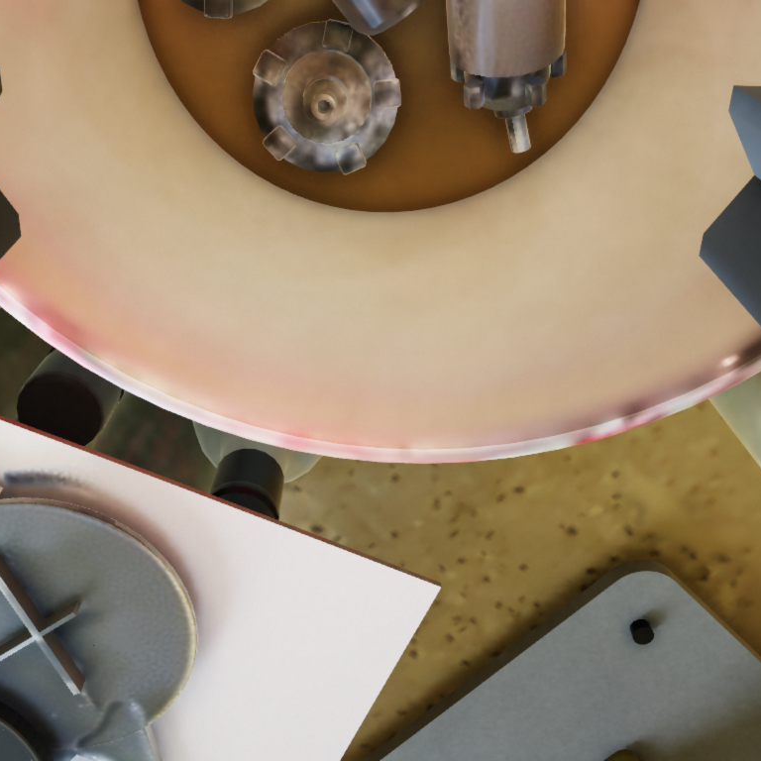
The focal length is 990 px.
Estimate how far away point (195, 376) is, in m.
0.167
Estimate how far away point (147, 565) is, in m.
0.305
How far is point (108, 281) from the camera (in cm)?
17.7
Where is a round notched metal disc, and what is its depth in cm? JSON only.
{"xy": [319, 111], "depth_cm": 23.8}
